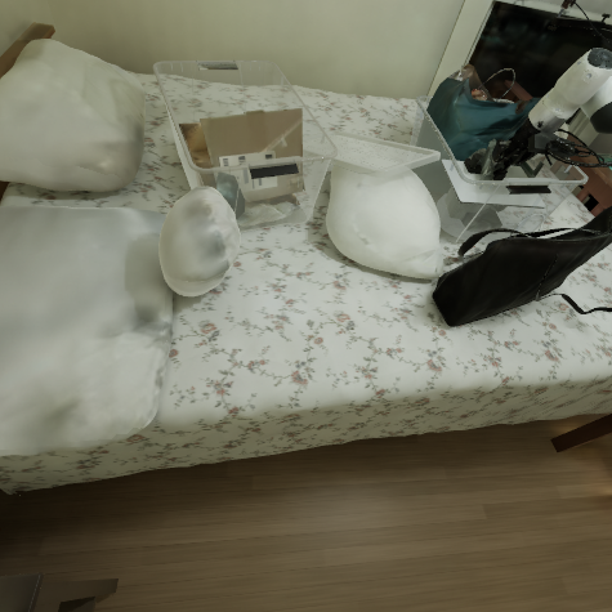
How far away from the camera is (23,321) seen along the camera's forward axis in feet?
2.401

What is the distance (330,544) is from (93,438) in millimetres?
1004

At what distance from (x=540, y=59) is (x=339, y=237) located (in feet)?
5.784

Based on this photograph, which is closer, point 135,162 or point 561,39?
point 135,162

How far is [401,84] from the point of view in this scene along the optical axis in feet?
6.024

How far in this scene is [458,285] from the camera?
918 mm

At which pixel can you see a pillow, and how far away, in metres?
(88, 98), 1.060 metres

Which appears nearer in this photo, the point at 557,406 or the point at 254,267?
the point at 254,267

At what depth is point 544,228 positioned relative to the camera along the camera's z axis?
1.310 m

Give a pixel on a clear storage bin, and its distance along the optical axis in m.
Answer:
[258, 184], 0.951 m

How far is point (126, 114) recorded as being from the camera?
113.2 cm

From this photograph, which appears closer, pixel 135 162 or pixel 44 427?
pixel 44 427

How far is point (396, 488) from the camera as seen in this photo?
1430mm

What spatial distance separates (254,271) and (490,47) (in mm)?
1787

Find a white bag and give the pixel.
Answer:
(205, 213)

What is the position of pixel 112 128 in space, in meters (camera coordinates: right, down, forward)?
(-0.560, -0.516, 1.052)

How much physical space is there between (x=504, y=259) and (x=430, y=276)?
242mm

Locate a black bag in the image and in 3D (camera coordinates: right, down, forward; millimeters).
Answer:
(527, 272), at (519, -78, 826)

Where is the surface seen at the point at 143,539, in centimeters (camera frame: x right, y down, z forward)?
(-55.0, 79.2, 122.2)

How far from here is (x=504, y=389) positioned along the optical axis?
0.929 meters

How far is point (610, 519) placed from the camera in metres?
1.475
